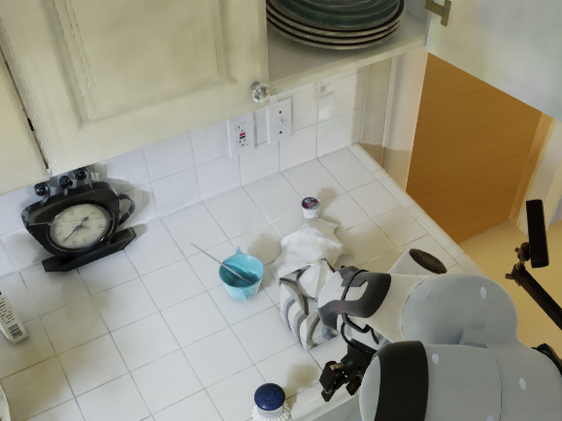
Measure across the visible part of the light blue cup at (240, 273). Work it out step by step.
Real span: about 9.9 cm
Edge pixels: (225, 260), (258, 288)
Span in the image = sqrt((258 - 225)^2 + (288 - 260)^2) = 43 px
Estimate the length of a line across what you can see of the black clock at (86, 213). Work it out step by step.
Real span: about 21.7 cm
Edge pixels: (32, 235), (130, 196)
Span in the image = sqrt((130 - 32)^2 + (235 - 196)^2) = 105 px
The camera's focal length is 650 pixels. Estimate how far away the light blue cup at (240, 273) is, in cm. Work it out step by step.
Depth = focal length * real span / span in the image = 650 * 9.9 / 43 = 149.7 cm
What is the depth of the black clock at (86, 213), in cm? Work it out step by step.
Depth = focal length * real span / span in the image = 650 * 21.7 / 105 = 134.3 cm
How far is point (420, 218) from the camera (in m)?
1.626
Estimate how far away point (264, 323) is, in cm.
140.4
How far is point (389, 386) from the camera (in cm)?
54.4
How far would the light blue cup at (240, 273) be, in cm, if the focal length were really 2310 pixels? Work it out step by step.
Depth = focal length * real span / span in the image = 2310 * 9.9 / 43 = 531.8 cm
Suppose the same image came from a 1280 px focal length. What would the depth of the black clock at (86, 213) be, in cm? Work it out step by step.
Depth = focal length * real span / span in the image = 1280 * 21.7 / 105 = 264.5 cm
